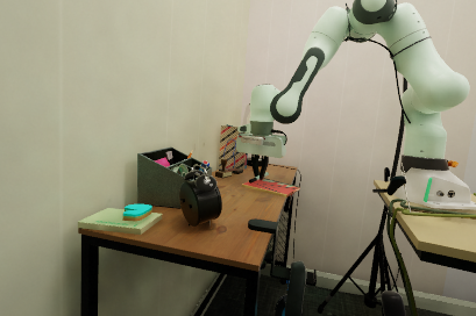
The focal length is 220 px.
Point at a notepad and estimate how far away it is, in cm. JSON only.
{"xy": [108, 223], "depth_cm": 42.7}
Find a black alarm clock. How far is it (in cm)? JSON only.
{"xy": [204, 192], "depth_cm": 44.9}
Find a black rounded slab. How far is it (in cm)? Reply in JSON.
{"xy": [264, 224], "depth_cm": 48.8}
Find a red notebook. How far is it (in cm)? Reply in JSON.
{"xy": [261, 185], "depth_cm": 81.5}
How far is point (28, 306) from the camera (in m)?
0.39
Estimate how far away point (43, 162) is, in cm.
38.6
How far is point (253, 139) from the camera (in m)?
0.76
